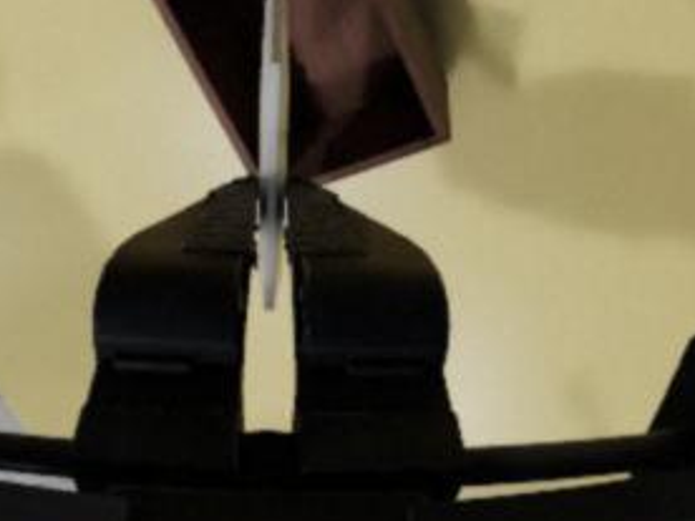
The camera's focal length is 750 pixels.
Given 3.5 inches, is the white sachet at (275, 187) nearer the camera than that? no
What depth would a depth sensor at the camera report for the spot at pixel (69, 222)? Reply in plain English. The camera is 13.3 inches from the spot at pixel (69, 222).
Report the point-to-point distance between the spot at pixel (585, 517) and the white sachet at (275, 187). Reply in plain English. Straight line: 4.2 inches.
